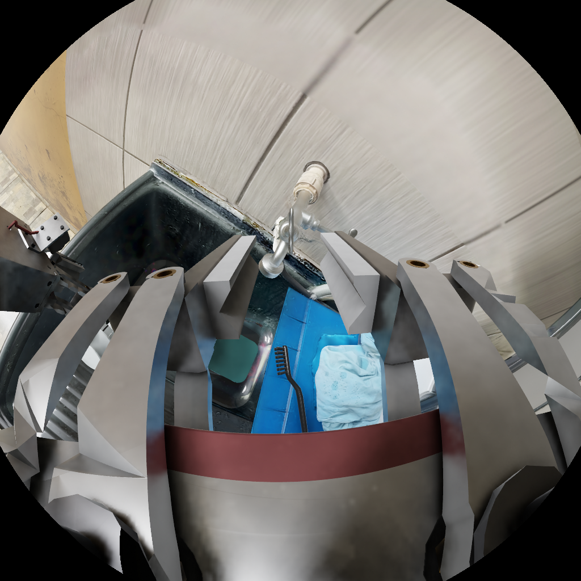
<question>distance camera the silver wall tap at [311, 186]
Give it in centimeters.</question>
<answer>26.3 cm.</answer>
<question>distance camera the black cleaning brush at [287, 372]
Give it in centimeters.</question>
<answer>29.5 cm.</answer>
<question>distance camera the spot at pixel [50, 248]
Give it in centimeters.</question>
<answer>11.3 cm.</answer>
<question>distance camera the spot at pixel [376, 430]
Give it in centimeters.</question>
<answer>1.8 cm.</answer>
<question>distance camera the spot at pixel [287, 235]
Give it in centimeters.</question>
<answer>17.5 cm.</answer>
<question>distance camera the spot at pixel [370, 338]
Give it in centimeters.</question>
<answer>35.6 cm.</answer>
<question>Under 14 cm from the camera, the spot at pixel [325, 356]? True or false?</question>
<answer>False.</answer>
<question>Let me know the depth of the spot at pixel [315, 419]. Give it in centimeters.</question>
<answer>29.9 cm.</answer>
